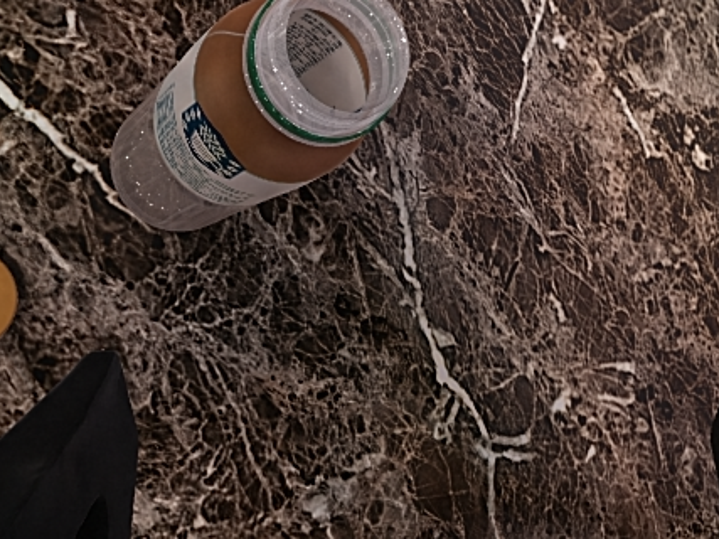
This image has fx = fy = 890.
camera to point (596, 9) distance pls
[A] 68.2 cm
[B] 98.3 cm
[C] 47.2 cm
C
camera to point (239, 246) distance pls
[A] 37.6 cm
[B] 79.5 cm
A
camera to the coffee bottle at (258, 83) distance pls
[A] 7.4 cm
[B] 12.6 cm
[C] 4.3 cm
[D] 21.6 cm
D
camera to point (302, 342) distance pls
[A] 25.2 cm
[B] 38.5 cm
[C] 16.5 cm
B
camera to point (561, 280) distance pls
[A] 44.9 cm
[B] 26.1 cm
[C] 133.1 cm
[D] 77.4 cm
A
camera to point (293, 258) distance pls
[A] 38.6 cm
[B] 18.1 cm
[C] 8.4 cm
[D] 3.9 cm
A
